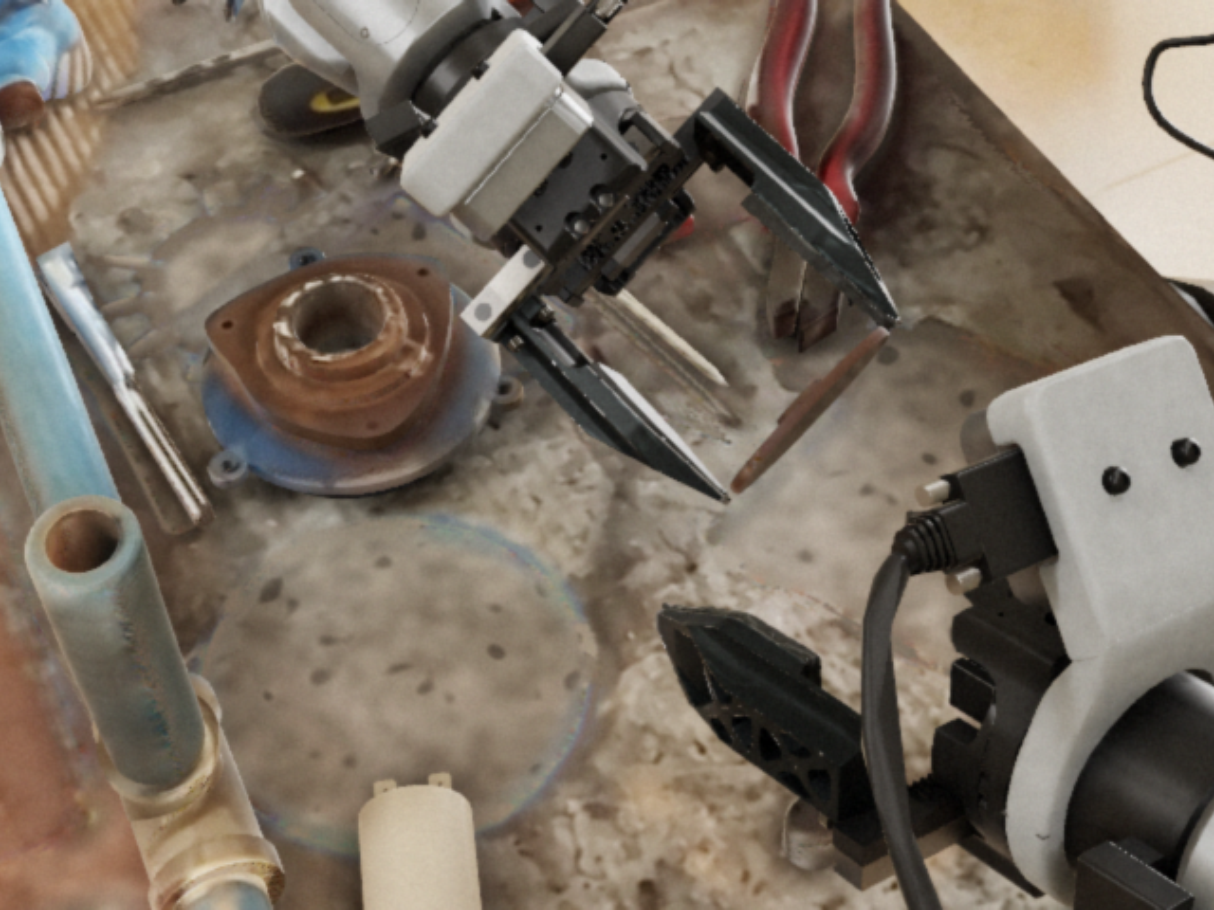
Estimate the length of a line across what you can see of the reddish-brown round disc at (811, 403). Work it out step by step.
Real size: about 5.8 cm
Opposite edges: (730, 485), (885, 330)
Size in pixels = sqrt((885 - 730)^2 + (485 - 330)^2) = 219 px
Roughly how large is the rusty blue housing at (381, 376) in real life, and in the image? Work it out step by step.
Real size: about 10.9 cm
Opposite edges: (203, 364), (523, 386)
Size in pixels = sqrt((523 - 203)^2 + (386 - 364)^2) = 321 px
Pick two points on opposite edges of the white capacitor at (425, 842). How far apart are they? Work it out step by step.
Real size: about 3.2 cm
Opposite edges: (360, 847), (474, 840)
Size in pixels = sqrt((474 - 360)^2 + (847 - 840)^2) = 114 px
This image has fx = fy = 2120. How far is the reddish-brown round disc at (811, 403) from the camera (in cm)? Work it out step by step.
Distance = focal length * real size / size in pixels = 2120 * 5.8 / 219 = 56.1 cm
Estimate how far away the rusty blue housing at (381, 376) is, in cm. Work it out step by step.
Distance = focal length * real size / size in pixels = 2120 * 10.9 / 321 = 72.0 cm
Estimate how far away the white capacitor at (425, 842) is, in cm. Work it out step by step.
Distance = focal length * real size / size in pixels = 2120 * 3.2 / 114 = 59.5 cm
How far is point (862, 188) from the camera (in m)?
0.79
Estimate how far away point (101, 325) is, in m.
0.74
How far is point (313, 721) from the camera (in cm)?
65.5
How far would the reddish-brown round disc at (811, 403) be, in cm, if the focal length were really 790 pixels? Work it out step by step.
Distance = focal length * real size / size in pixels = 790 * 5.8 / 219 = 20.9 cm
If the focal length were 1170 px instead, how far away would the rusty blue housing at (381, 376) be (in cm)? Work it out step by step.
Distance = focal length * real size / size in pixels = 1170 * 10.9 / 321 = 39.7 cm
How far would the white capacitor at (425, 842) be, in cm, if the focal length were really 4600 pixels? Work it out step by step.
Distance = focal length * real size / size in pixels = 4600 * 3.2 / 114 = 129.1 cm
